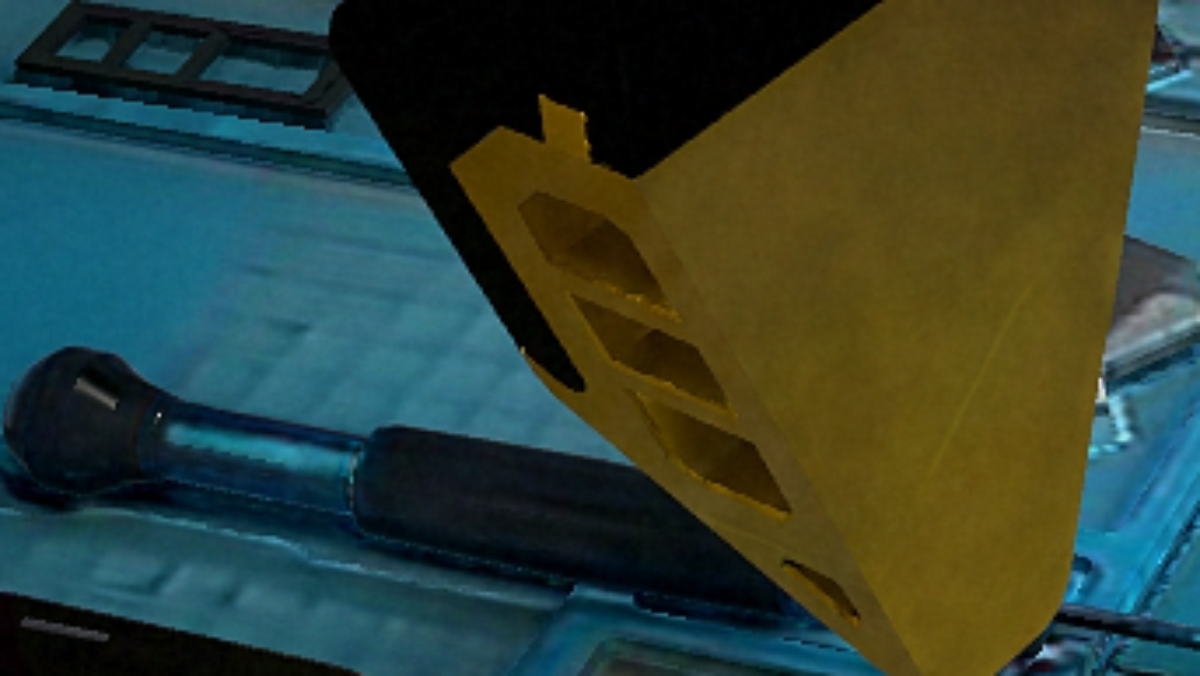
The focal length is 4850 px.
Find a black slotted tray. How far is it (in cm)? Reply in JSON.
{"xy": [320, 92], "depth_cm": 51.2}
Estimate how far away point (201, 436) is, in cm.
45.4
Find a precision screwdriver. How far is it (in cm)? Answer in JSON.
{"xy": [75, 397], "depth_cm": 45.5}
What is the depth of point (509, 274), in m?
0.32
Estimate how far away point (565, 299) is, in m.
0.32
